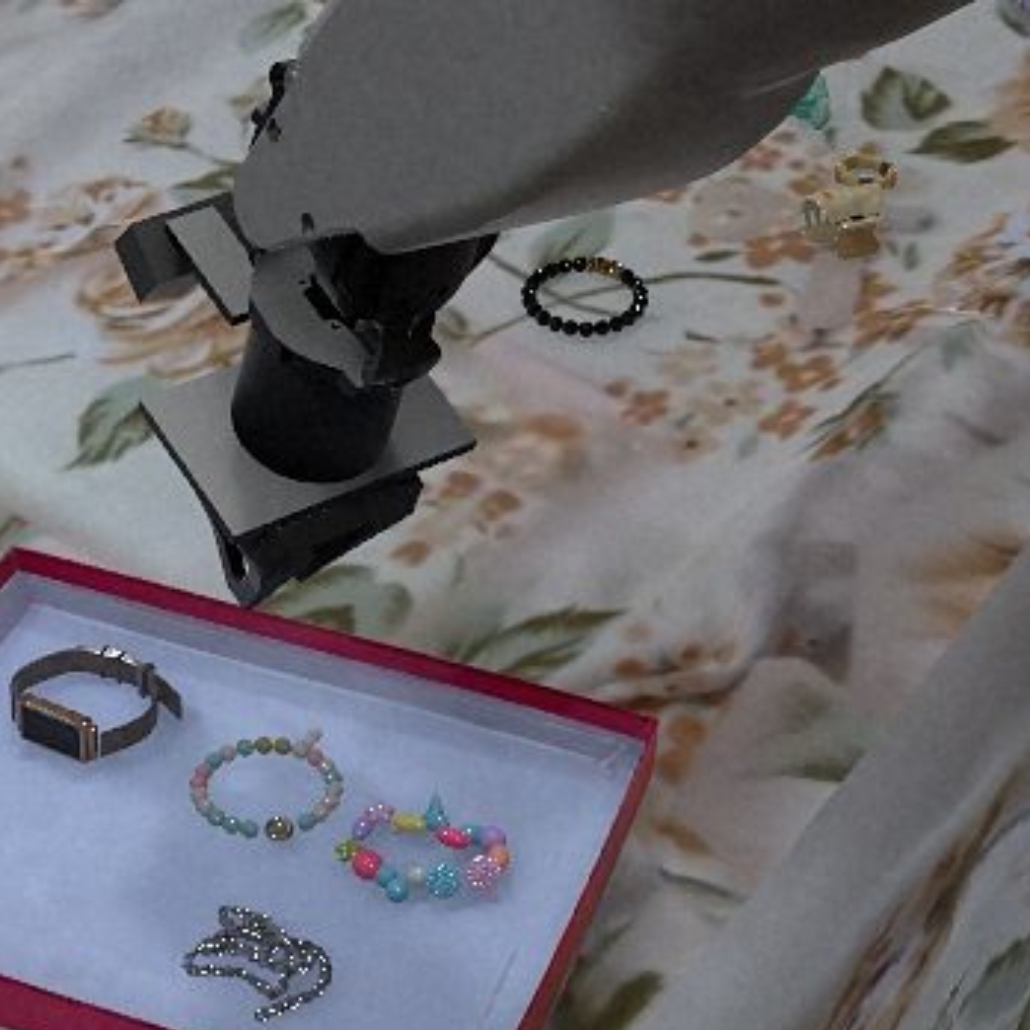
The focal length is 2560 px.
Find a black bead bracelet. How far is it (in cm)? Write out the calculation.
Position in the image: (611, 327)
Endpoints: (524, 297), (648, 297)
Size in pixels = 648 - 524 = 124 px
True size: about 6.0 cm
Distance = focal length * true size / size in pixels = 2560 * 6.0 / 124 = 123.9 cm
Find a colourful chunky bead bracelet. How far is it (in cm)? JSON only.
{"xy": [480, 871], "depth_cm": 96.6}
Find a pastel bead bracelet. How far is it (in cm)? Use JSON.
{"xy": [199, 797], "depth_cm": 100.8}
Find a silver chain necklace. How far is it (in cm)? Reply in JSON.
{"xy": [264, 933], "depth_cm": 95.7}
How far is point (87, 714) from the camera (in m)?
1.053
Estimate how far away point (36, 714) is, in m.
1.022
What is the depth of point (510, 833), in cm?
100.2
